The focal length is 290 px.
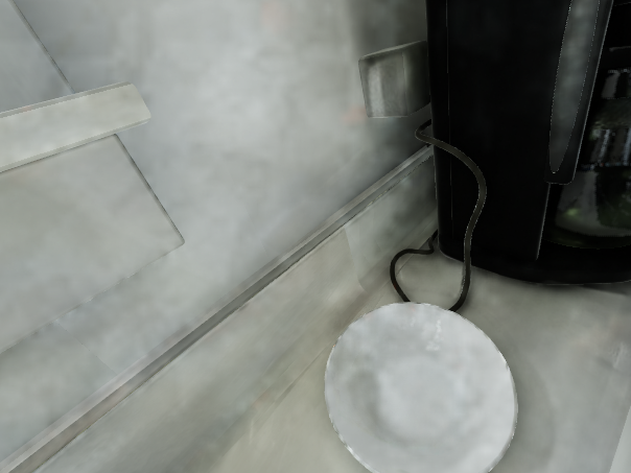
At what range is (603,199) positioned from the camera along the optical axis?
0.22 metres

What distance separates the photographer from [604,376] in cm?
20.5

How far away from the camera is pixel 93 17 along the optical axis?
0.15 m

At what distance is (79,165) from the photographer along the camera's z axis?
15.4cm

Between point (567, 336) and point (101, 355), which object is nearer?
point (101, 355)

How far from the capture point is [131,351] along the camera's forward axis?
211mm

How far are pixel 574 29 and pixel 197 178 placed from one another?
26.5 cm

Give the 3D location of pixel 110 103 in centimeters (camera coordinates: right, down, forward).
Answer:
(-10.2, -6.7, 14.7)

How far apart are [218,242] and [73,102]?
0.394 ft

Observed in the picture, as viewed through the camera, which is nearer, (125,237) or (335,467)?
(125,237)

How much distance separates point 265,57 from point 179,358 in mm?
231

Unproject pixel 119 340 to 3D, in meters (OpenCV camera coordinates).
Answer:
(-0.131, 0.070, 0.204)

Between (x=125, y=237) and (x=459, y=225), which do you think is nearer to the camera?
(x=125, y=237)

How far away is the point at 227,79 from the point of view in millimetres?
201

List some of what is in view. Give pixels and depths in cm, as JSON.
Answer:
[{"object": "white bowl", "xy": [435, 363], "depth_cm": 24.4}]

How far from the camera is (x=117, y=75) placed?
0.16 meters

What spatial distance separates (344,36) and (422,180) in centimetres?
20.0

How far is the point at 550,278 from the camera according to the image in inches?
10.60
